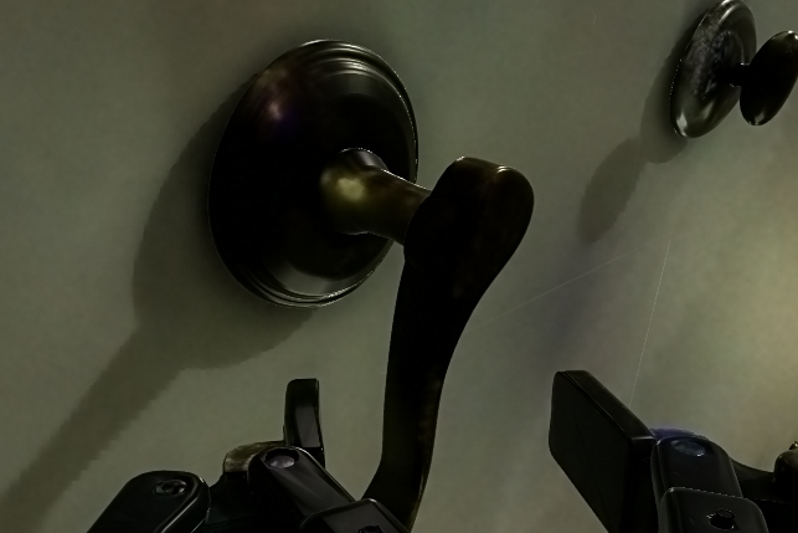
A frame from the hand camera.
**How much farther forward along the tool axis is the surface at <184, 333> than the fingertips? (Unit: centimetres) Format: JSON**
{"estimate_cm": 1.4}

**Fingertips to the surface at <376, 159>: how far? (Unit: centimetres) Format: JSON**
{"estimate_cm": 6.1}

**whats the distance to the surface at <255, 247> from the gripper fingers
(Unit: centimetres) Format: JSON**
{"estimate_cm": 5.8}

**Distance and direction, both horizontal and vertical, from the gripper's aim to the surface at <184, 333>? (Unit: centimetres) Format: JSON Count right and up as positive.**
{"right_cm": -6.2, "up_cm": 1.4}

